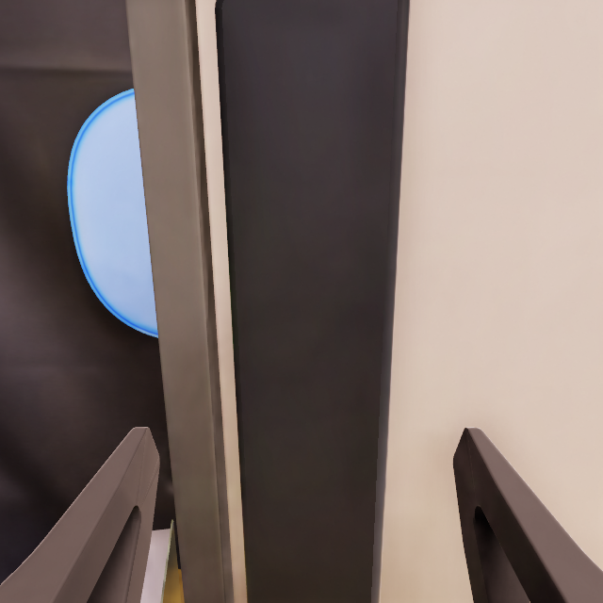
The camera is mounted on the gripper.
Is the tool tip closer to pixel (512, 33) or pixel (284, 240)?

Pixel (284, 240)

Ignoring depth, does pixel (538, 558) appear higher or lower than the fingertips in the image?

Lower

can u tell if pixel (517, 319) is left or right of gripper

Right

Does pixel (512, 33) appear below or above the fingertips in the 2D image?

Above

